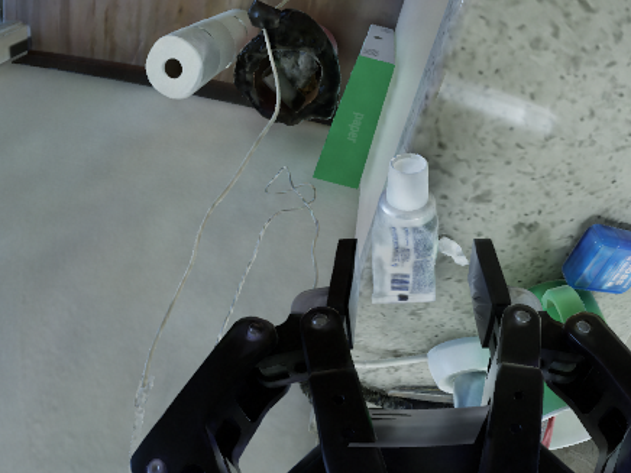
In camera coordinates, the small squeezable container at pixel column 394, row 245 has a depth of 18.0 centimeters.
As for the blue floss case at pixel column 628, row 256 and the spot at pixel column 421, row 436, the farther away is the blue floss case at pixel column 628, row 256.
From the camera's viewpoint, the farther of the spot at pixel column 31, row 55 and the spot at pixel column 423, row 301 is the spot at pixel column 31, row 55.
